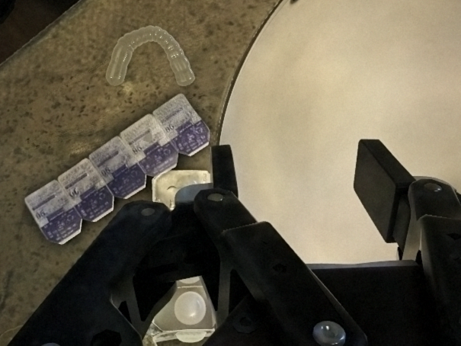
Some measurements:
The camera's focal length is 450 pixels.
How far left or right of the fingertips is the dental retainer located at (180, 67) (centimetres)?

It comes to 5.3 cm to the left.

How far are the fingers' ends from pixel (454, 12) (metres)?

0.401 m away.

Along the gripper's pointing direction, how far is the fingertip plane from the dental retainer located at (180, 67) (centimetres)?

19.4 cm or so.

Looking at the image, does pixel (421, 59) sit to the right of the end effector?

yes

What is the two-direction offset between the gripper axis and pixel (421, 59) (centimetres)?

Shift 20.3 cm to the right and 3.3 cm down.

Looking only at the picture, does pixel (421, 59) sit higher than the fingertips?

Yes.

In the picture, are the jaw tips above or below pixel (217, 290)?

The jaw tips appear above pixel (217, 290) in the picture.

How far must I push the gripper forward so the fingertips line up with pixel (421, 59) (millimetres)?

325 mm along the approach axis.

